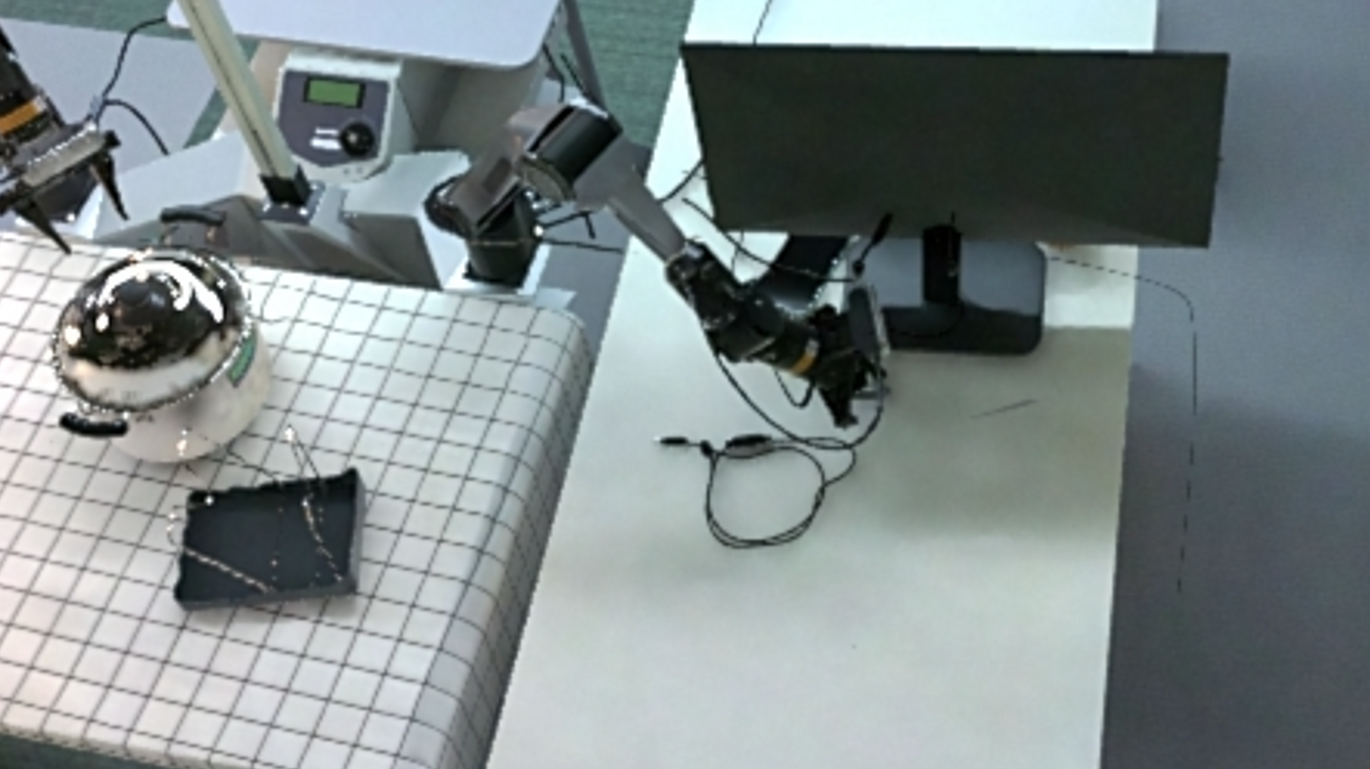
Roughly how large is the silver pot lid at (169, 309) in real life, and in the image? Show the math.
Actual size ≈ 20.9 cm
Opposite edges: (81, 399), (219, 260)
Apparent size = √((219 - 81)² + (399 - 260)²) = 196 px
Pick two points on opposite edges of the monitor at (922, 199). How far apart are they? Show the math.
Actual size ≈ 55.0 cm
Opposite edges: (710, 195), (1214, 206)
Apparent size = √((1214 - 710)² + (206 - 195)²) = 504 px
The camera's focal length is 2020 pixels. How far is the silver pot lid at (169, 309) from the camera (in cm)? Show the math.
Distance from the camera = focal length × actual size / apparent size = 2020 × 20.9 / 196 = 215.4 cm
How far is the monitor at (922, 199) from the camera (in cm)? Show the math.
Distance from the camera = focal length × actual size / apparent size = 2020 × 55.0 / 504 = 220.4 cm
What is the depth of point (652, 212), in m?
2.05
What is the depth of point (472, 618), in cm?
213.8
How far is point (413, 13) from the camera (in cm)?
262.1
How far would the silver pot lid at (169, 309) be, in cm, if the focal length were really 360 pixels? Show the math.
Distance from the camera = focal length × actual size / apparent size = 360 × 20.9 / 196 = 38.4 cm
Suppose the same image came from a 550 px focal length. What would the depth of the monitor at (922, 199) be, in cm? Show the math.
Distance from the camera = focal length × actual size / apparent size = 550 × 55.0 / 504 = 60.0 cm
